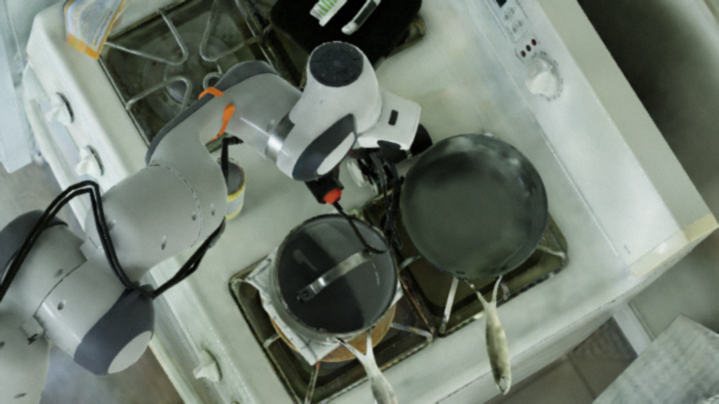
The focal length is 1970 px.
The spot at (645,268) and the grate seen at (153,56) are 0.75 metres apart.
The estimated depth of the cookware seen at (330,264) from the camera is 2.61 metres.
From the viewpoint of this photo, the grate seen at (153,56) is 2.78 metres away.
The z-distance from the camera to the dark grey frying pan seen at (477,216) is 2.76 metres.
